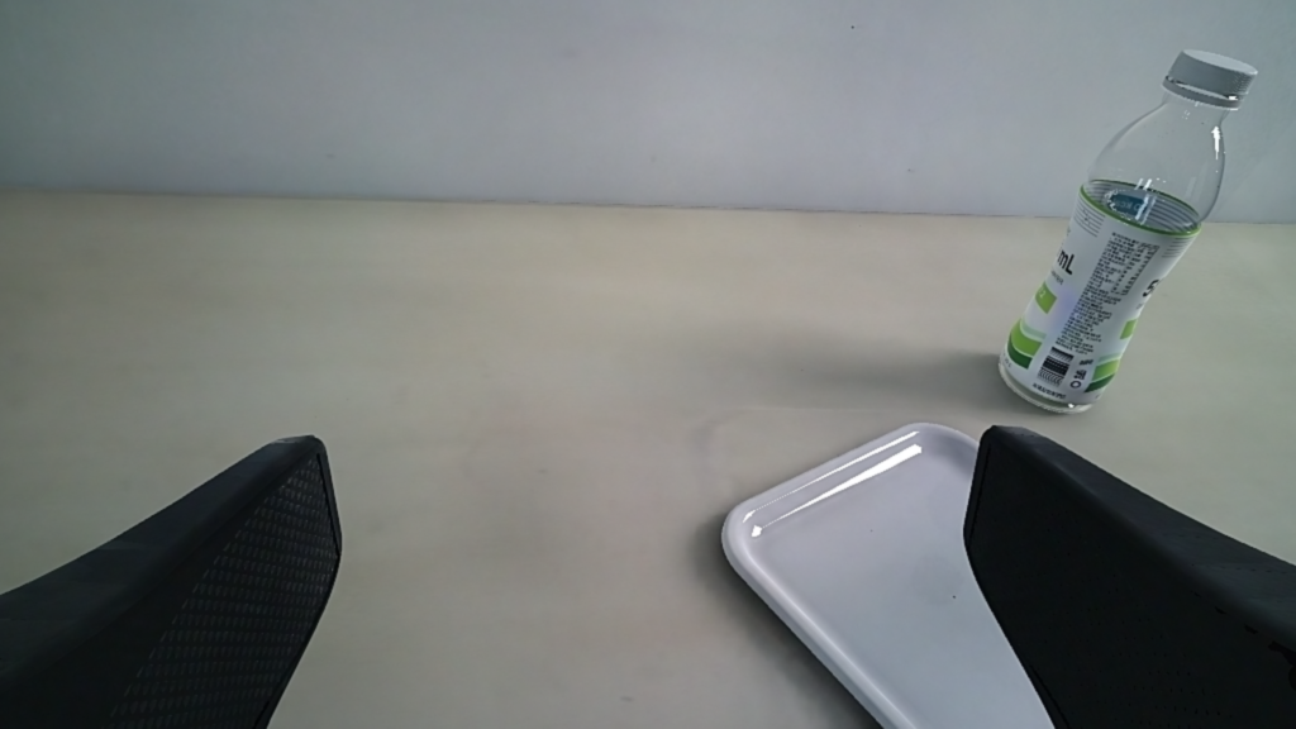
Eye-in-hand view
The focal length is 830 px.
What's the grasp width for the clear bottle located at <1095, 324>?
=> That'd be about 2.5 inches.
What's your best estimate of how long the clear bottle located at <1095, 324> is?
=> 8.2 inches.
